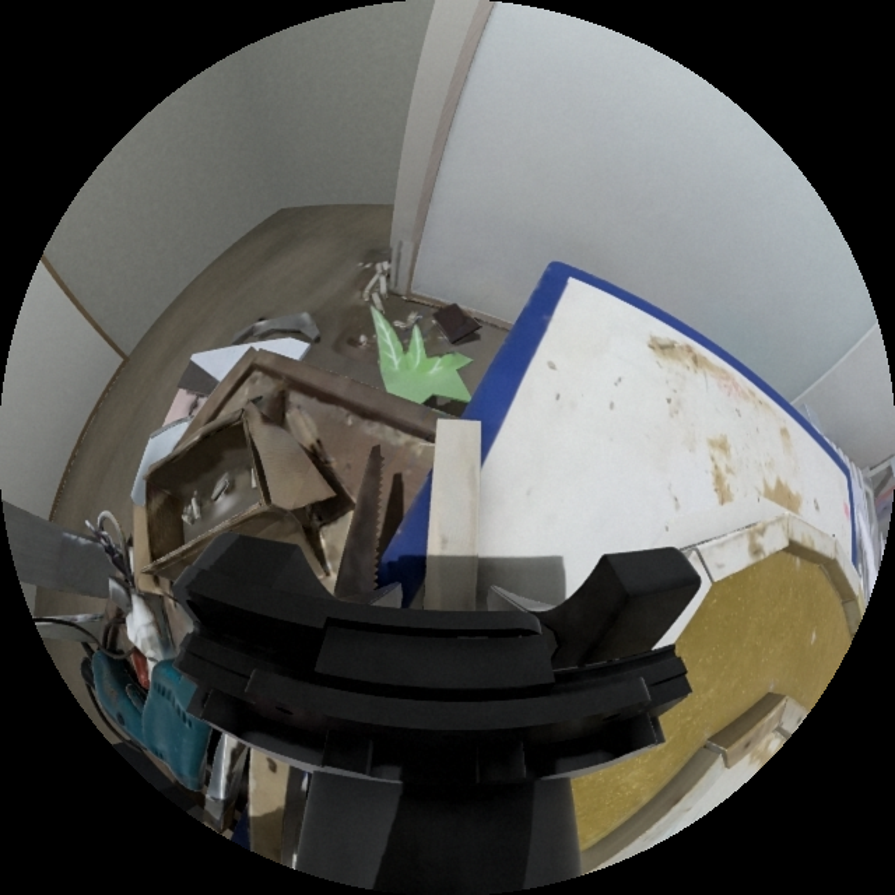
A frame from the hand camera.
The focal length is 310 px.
gripper-frame offset to point <287, 421> - 6 in to the left, 1 in up, 6 in forward.
the hand saw @ <351, 578> lateral side vs the fingertips - Left.
TCP lateral offset to point <671, 536> - 6 in to the right.
point <186, 446> side relative to gripper (left/right) - Left.
fingertips to the light wooden block @ <460, 497> - 2 in.
